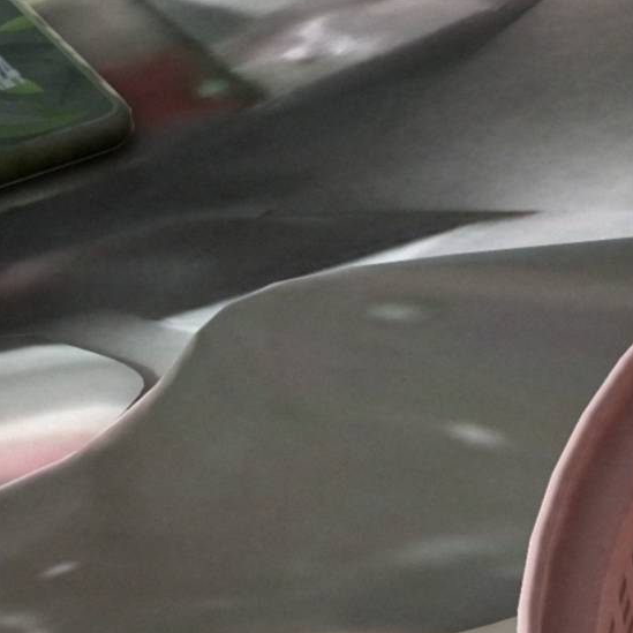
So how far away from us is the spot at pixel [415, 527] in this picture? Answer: 50.6 cm
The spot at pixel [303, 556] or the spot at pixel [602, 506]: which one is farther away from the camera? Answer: the spot at pixel [303, 556]
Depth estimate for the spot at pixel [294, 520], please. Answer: 50.9 cm
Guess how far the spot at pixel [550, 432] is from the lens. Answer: 51.0 cm
